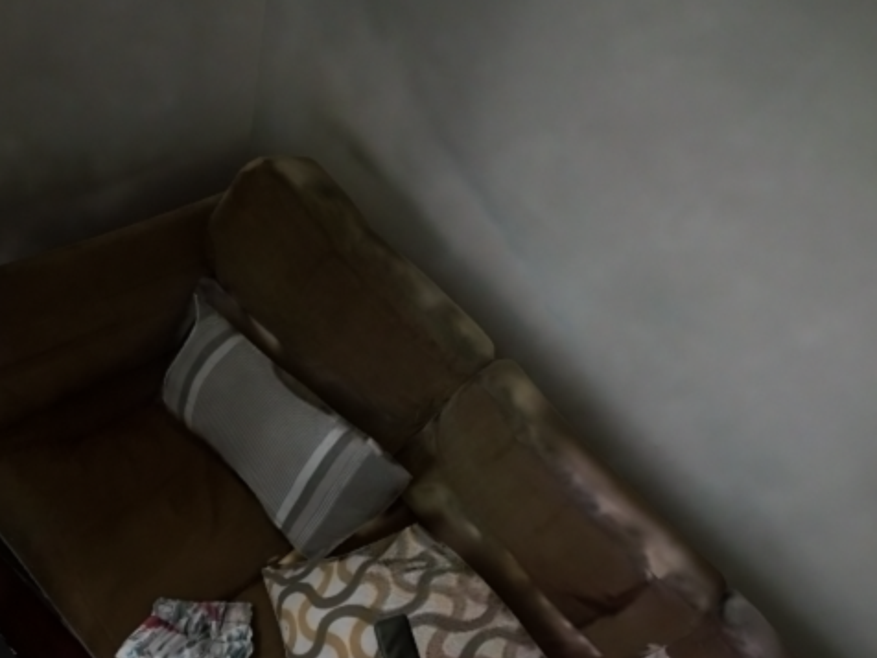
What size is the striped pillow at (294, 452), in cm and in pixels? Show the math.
Real span ~ 58.2 cm
Opposite edges: (185, 342), (366, 524)
Span in the image = sqrt((366 - 185)**2 + (524 - 342)**2) = 257 px
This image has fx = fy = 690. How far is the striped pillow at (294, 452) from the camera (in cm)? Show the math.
Depth = focal length * real span / span in the image = 690 * 58.2 / 257 = 156.3 cm
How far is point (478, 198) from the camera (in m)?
1.631
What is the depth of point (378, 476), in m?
1.437
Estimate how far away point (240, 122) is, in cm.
200.8
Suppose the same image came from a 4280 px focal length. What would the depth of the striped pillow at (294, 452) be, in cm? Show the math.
Depth = focal length * real span / span in the image = 4280 * 58.2 / 257 = 969.2 cm
